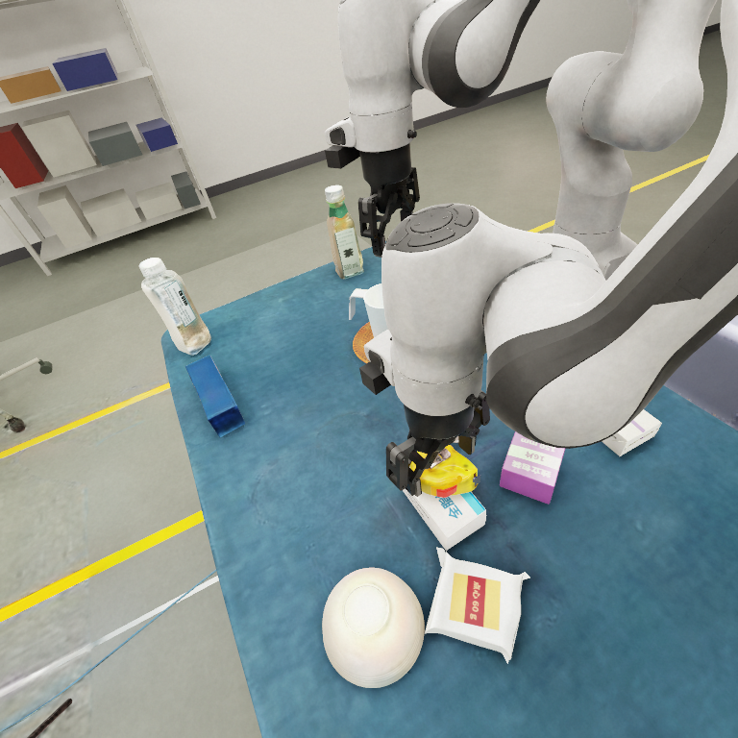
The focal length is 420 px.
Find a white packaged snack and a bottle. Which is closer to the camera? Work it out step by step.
White packaged snack: pixel (492, 606), depth ~ 45.6 cm
Bottle: pixel (338, 227), depth ~ 93.2 cm
Comparison: 45.6 < 93.2
Closer to the camera: white packaged snack
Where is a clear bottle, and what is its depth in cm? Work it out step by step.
Position in the image: (185, 315)
Edges: (157, 275), (201, 349)
Size in the image = sqrt((201 - 157)**2 + (349 - 275)**2) = 86 px
Physical size ~ 17.4 cm
Depth = focal length * physical size / size in the image = 420 * 17.4 / 86 = 85.0 cm
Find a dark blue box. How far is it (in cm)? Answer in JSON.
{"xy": [219, 396], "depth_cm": 71.3}
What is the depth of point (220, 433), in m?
0.709
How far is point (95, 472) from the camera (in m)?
1.627
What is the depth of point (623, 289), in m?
0.222
